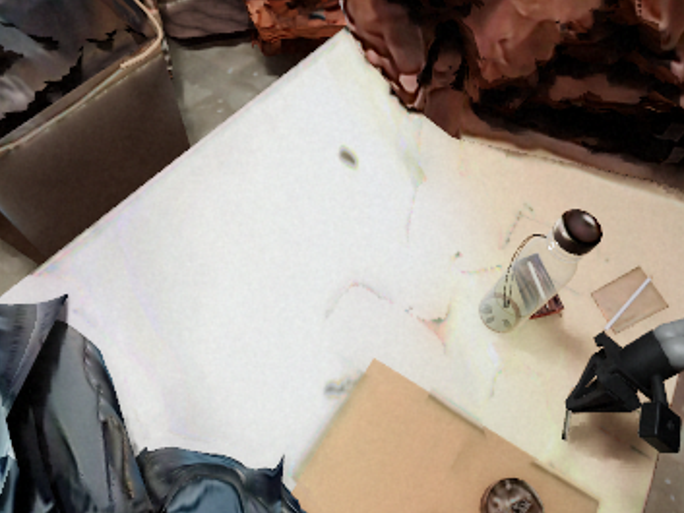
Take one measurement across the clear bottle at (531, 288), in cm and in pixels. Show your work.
Actual size ≈ 7.0 cm
Opposite edges: (507, 269), (547, 301)
Size in the image = √((547 - 507)² + (301 - 269)²) = 51 px
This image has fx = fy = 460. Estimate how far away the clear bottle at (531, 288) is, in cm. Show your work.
Depth = focal length · actual size / size in the image = 460 · 7.0 / 51 = 63.1 cm
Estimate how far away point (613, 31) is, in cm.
76.0
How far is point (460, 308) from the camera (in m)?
0.755
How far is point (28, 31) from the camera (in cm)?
127.0
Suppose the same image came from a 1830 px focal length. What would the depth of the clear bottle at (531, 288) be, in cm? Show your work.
Depth = focal length · actual size / size in the image = 1830 · 7.0 / 51 = 251.2 cm
